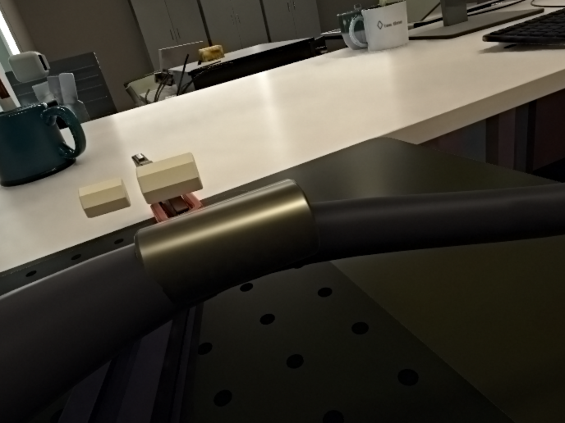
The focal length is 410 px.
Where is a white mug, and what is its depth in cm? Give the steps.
Location: (383, 33)
Edge pixels: (349, 33), (407, 22)
Size in pixels = √((407 - 349)² + (33 - 22)²) = 59 px
True size ≈ 13.4 cm
Depth = focal length × true size / size in pixels = 410 × 13.4 / 59 = 93.1 cm
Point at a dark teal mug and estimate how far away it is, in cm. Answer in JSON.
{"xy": [15, 157], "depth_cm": 54.2}
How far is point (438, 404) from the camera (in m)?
0.110
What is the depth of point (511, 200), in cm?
6.3
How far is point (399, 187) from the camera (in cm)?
26.4
